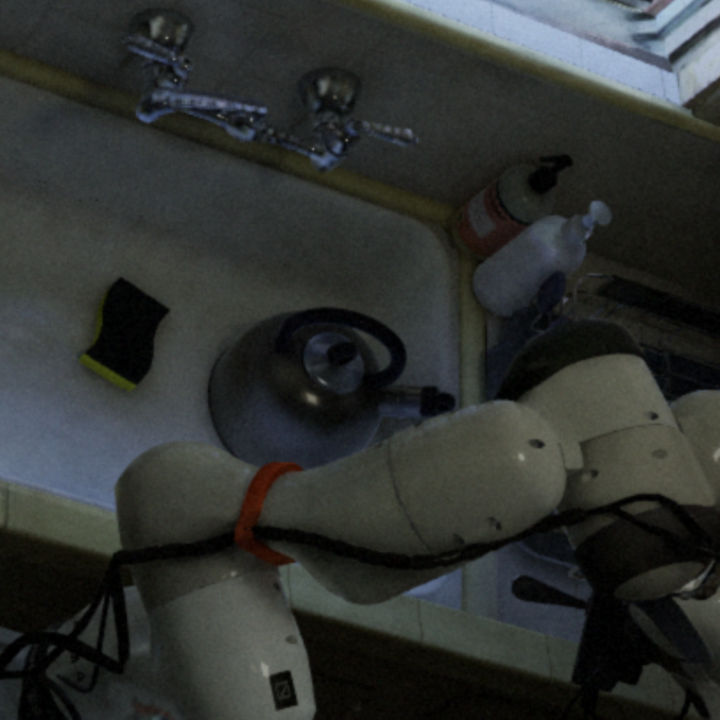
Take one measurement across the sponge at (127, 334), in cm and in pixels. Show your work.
Physical span ≈ 6.8 cm
Edges: (97, 323), (153, 344)
Apparent span = sqrt((153 - 97)^2 + (344 - 323)^2) = 60 px
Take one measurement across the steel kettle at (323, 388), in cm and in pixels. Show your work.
Physical span ≈ 21.4 cm
Edges: (208, 388), (398, 388)
Apparent span = 398 - 208 = 190 px
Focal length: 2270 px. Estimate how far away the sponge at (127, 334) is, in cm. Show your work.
Distance = focal length * physical span / apparent span = 2270 * 6.8 / 60 = 257.3 cm
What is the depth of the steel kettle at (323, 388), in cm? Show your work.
Distance = focal length * physical span / apparent span = 2270 * 21.4 / 190 = 255.7 cm
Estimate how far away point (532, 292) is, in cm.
254.1
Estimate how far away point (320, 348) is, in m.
2.51
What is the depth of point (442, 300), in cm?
260.2
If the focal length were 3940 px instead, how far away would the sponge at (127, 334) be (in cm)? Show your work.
Distance = focal length * physical span / apparent span = 3940 * 6.8 / 60 = 446.5 cm
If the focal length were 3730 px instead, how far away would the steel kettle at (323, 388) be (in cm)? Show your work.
Distance = focal length * physical span / apparent span = 3730 * 21.4 / 190 = 420.1 cm
